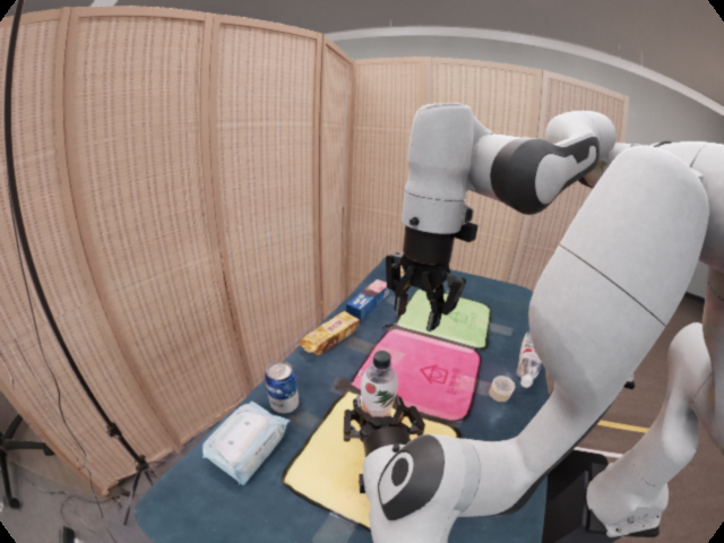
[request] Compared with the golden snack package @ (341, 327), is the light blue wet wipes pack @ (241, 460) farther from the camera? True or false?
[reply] false
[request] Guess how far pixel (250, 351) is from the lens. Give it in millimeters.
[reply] Approximately 1323 millimetres.
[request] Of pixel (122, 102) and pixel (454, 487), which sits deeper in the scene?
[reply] Pixel (122, 102) is the more distant one.
